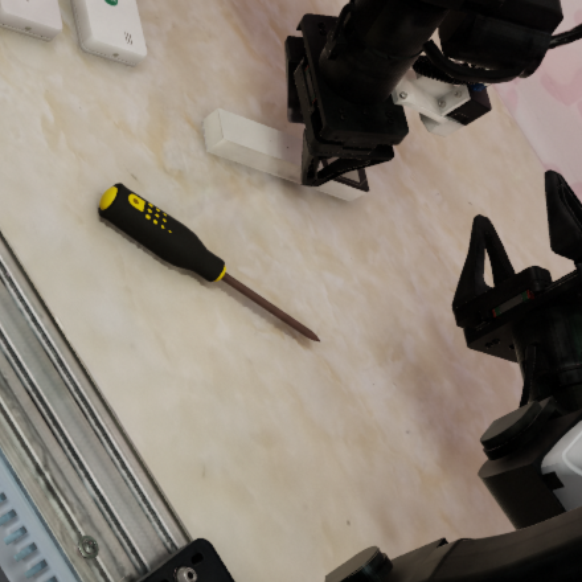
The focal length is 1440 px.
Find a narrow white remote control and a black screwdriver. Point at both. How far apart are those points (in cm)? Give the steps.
Narrow white remote control: pixel (220, 132), depth ≈ 107.0 cm
Black screwdriver: pixel (138, 225), depth ≈ 96.2 cm
Offset in the image plane ≈ 9.2 cm
Depth offset = 107.0 - 96.2 = 10.8 cm
Total distance = √(offset in the image plane² + depth offset²) = √(9.2² + 10.8²) = 14.2 cm
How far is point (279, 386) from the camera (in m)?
1.020
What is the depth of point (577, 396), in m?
0.904
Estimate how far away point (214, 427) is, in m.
0.956
